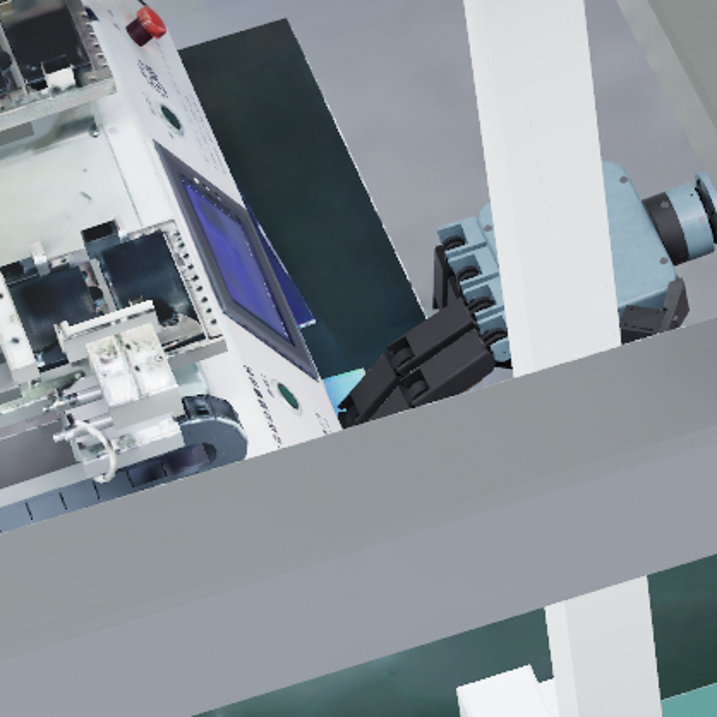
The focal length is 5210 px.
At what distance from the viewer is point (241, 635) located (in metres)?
1.387

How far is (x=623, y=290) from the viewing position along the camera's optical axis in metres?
2.907

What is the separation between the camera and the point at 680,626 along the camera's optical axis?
2.770 meters

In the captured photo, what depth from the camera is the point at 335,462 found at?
1.396 meters

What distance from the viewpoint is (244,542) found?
4.526 feet

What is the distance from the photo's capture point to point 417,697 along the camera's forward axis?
275.8 centimetres

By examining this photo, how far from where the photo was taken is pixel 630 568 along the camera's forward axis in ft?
4.643

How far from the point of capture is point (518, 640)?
9.108ft

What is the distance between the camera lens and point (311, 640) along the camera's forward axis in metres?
1.397

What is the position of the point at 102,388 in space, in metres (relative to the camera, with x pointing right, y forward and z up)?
(-0.135, 2.746, -0.016)

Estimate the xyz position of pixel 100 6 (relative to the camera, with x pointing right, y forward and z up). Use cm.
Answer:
(-15.3, 309.1, 20.8)

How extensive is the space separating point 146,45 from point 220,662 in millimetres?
1748

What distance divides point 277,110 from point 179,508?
71.20 inches

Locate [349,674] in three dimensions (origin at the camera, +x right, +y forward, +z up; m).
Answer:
(-0.005, 2.773, -0.169)
